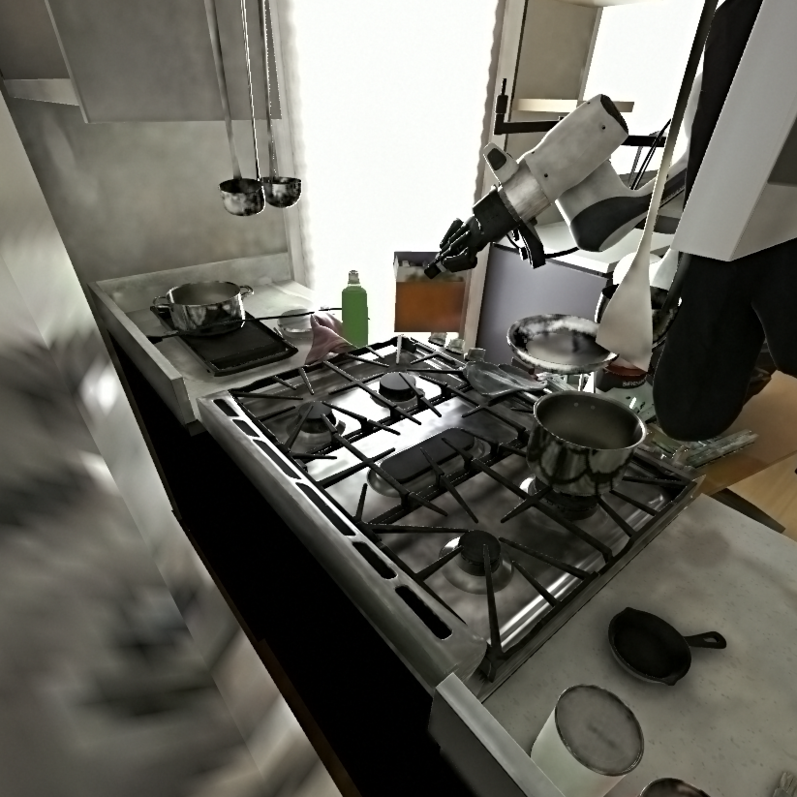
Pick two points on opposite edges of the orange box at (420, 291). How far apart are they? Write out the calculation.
Actual span: about 14.2 cm
Edge pixels: (392, 291), (464, 293)
Span in the image = sqrt((464 - 392)^2 + (293 - 291)^2) = 72 px
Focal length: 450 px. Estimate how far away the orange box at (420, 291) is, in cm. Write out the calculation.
Distance = focal length * actual span / span in the image = 450 * 14.2 / 72 = 88.8 cm
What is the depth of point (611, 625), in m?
0.572
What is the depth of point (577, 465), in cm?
67.9
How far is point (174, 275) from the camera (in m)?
1.440
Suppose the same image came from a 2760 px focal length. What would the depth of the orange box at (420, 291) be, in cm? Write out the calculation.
Distance = focal length * actual span / span in the image = 2760 * 14.2 / 72 = 544.3 cm
